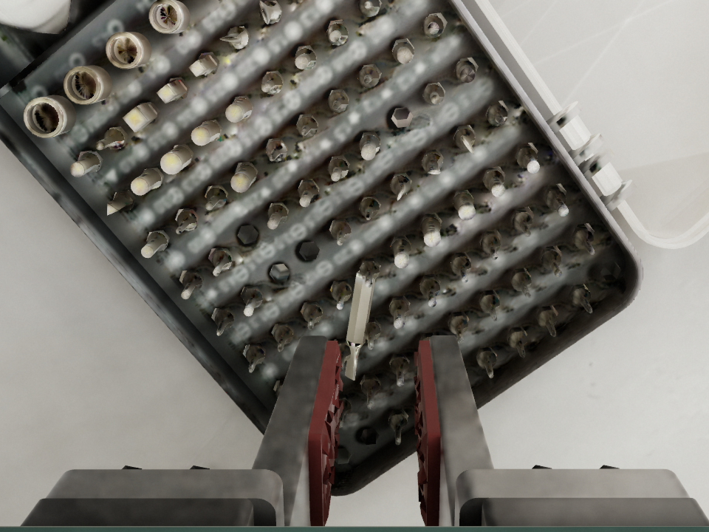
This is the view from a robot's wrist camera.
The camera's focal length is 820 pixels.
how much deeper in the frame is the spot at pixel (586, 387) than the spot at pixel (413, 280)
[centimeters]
4.9 centimeters.
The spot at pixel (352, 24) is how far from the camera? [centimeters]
17.2 centimeters.
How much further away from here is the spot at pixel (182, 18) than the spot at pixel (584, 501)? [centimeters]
7.7 centimeters.
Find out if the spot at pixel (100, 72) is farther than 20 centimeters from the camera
Nope.
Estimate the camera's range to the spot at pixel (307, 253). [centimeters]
19.2 centimeters.
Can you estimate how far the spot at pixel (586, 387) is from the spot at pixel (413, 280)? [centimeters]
8.0 centimeters.
